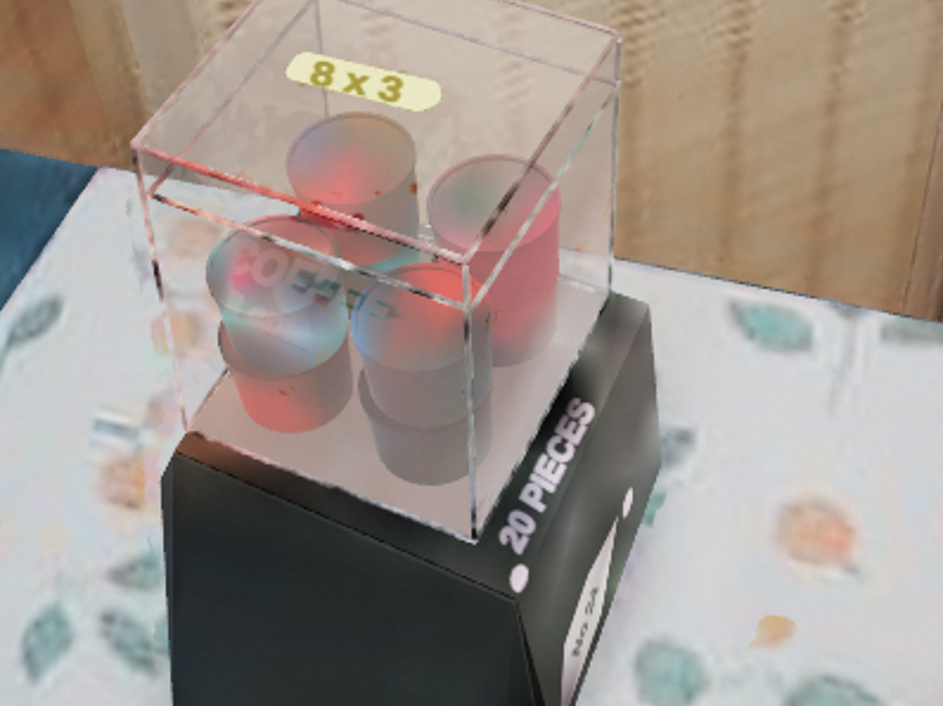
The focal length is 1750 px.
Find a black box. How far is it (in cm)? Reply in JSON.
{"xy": [479, 657], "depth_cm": 45.7}
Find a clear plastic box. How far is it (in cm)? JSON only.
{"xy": [432, 136], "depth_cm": 39.3}
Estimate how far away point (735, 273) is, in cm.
112.4
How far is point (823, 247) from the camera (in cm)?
114.2
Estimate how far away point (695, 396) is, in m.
0.577
